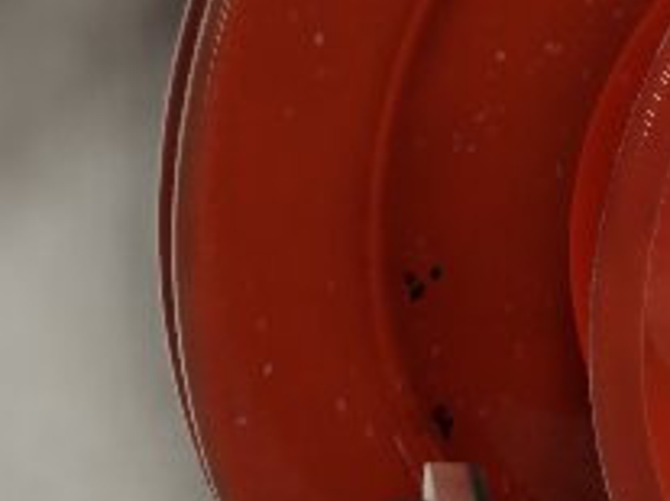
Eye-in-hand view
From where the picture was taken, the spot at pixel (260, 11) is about 7.9 inches away.
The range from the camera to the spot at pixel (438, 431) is 10.0 inches.
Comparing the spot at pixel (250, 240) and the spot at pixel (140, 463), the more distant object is the spot at pixel (140, 463).
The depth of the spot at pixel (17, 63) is 8.8 inches.
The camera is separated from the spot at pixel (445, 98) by 9.5 inches.
